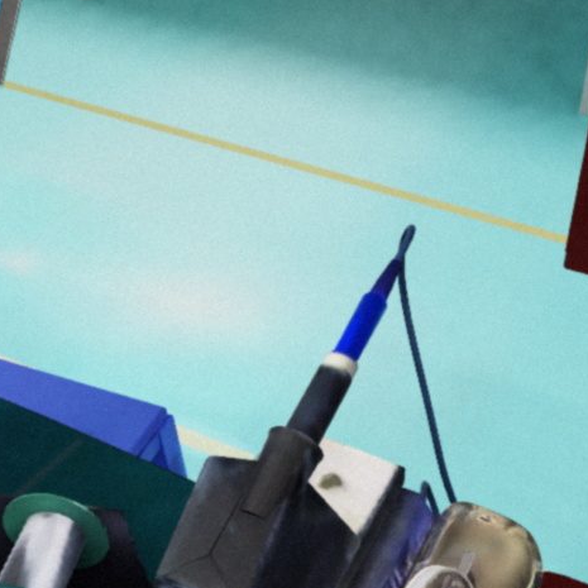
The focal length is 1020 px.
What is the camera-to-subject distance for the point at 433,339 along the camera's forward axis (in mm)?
1962

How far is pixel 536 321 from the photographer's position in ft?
6.586

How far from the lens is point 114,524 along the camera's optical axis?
57.7 centimetres

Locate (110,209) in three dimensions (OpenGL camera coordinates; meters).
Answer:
(-0.418, 0.193, -2.341)

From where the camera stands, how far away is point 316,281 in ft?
6.943

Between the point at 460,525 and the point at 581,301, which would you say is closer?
the point at 460,525

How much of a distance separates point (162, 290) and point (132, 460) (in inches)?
54.74

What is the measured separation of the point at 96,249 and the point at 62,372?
0.403 meters

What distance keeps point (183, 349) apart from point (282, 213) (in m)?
0.522

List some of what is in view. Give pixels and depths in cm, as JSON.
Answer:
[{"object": "black soldering iron stand", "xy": [242, 574], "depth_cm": 44.5}, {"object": "blue cord", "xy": [402, 285], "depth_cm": 61.2}]

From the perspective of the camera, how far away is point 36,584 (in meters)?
0.540

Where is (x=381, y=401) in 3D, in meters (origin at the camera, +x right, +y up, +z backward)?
(0.157, -0.193, -1.820)

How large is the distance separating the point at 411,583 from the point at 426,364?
1.410m

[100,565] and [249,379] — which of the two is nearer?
[100,565]

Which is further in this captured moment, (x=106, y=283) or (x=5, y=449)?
(x=106, y=283)

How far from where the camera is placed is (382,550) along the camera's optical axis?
20.75 inches

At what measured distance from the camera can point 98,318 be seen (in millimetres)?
2015

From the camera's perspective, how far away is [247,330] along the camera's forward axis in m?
1.984
